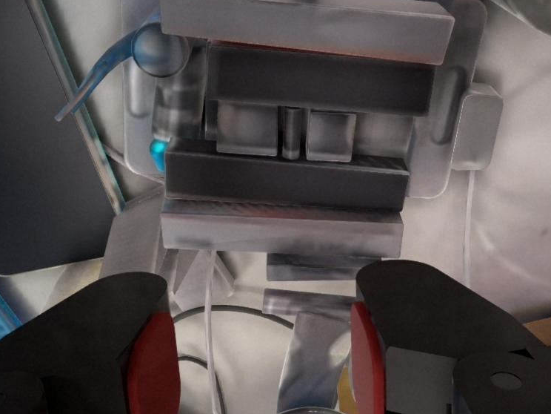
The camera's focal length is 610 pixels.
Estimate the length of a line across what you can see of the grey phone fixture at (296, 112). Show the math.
Physical size ≈ 17.0 cm
Endpoints: (116, 42), (450, 173)
Size in pixels = √((450 − 116)² + (173 − 42)²) = 359 px
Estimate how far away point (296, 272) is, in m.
0.25
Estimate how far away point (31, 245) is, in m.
0.32
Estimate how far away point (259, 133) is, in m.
0.24
